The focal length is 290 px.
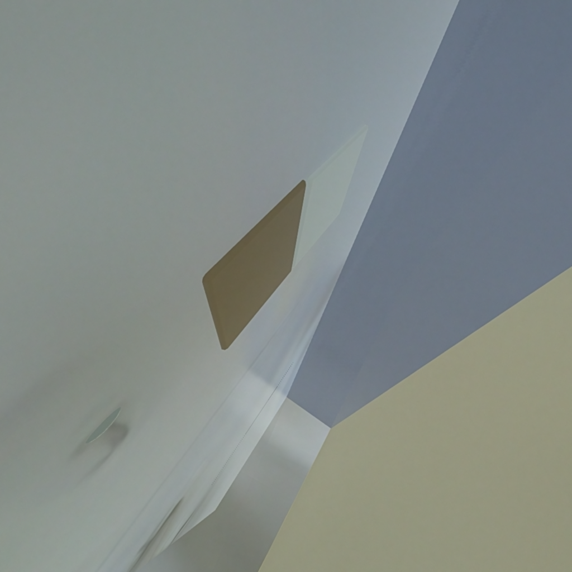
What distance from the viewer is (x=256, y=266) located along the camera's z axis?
0.164 metres

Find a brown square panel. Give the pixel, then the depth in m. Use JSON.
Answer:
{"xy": [233, 275], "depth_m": 0.143}

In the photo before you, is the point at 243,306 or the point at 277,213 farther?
the point at 243,306

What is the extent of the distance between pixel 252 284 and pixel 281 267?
0.133ft

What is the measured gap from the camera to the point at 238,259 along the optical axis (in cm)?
13.9

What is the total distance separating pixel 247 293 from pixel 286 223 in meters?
0.048

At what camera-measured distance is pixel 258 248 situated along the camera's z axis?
15.3cm

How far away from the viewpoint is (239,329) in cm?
19.8

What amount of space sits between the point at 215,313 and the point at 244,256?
1.34 inches

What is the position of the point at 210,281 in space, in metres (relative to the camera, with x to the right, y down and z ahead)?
(-0.033, -0.002, 0.127)

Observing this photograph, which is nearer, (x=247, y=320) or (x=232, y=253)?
(x=232, y=253)

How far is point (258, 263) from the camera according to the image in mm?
165

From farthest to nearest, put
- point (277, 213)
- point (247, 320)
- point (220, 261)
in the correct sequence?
point (247, 320), point (277, 213), point (220, 261)

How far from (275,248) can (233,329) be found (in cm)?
5.8

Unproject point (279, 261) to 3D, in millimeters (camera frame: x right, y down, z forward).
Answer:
(-5, -16, 196)

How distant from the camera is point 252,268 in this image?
0.161 m

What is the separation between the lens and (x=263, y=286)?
19.5 cm

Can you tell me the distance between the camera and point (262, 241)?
0.502ft
